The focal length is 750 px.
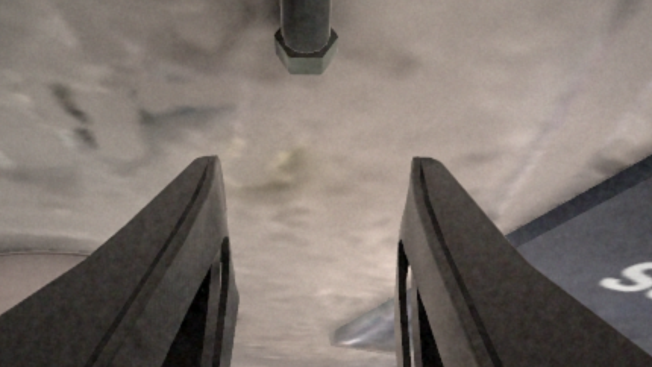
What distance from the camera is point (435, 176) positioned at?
0.100m

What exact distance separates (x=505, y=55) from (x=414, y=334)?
0.070 meters

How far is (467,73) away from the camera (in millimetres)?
156

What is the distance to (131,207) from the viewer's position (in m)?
0.211

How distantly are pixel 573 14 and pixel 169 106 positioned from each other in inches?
3.46

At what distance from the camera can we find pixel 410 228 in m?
0.096

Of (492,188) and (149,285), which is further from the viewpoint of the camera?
(492,188)

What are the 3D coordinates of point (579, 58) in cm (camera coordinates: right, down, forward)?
(5.2, -2.6, 15.1)

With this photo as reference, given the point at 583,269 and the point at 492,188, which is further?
the point at 583,269

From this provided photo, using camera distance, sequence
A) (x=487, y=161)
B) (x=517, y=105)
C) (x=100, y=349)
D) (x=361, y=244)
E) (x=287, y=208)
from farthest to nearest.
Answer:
1. (x=361, y=244)
2. (x=287, y=208)
3. (x=487, y=161)
4. (x=517, y=105)
5. (x=100, y=349)

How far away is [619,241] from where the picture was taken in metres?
0.217

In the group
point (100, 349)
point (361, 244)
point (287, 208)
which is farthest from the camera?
point (361, 244)

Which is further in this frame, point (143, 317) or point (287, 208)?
point (287, 208)

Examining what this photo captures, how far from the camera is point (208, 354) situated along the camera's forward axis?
103 millimetres

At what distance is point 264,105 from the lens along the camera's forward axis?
6.57 inches

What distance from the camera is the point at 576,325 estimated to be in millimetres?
64

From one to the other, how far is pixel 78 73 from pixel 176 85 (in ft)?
0.067

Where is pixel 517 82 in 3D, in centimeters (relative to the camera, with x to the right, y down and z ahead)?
(4.1, -2.2, 15.9)

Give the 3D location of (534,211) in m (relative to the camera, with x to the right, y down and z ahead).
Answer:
(0.060, 0.008, 0.213)

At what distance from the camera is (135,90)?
162 mm

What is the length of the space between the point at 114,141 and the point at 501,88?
0.301ft

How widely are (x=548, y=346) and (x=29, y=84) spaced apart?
0.437 ft
